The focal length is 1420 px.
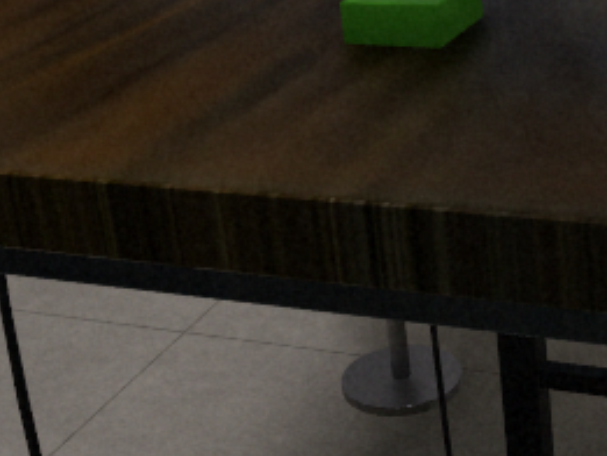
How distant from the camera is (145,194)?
286mm

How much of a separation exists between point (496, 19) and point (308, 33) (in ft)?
0.161

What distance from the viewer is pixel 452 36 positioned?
13.71 inches

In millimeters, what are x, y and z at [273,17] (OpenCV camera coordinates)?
(-8, -58, 388)

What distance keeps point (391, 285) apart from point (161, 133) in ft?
0.236

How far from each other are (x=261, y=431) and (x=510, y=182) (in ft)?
4.450

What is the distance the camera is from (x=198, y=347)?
179.4cm

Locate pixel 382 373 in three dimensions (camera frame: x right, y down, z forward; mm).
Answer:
(92, 167, 1653)

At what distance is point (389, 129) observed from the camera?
0.298m

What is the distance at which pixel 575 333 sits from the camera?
313mm

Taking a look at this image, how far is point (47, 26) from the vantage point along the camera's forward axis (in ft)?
1.336

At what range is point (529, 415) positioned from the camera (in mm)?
1323

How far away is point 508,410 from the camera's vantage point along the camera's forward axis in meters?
1.332
